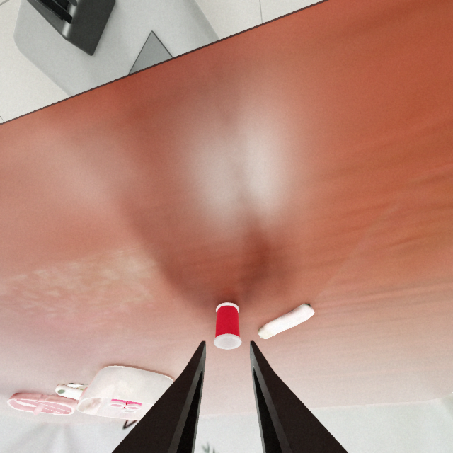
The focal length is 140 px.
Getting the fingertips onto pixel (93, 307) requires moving 13.2 cm to the left, 1.3 cm up and 2.9 cm forward.
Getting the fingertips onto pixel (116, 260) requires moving 8.6 cm to the left, 7.0 cm up and 0.6 cm forward.
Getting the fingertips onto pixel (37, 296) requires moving 17.6 cm to the left, 2.8 cm up and 2.2 cm forward.
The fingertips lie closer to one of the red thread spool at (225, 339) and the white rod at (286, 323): the red thread spool.
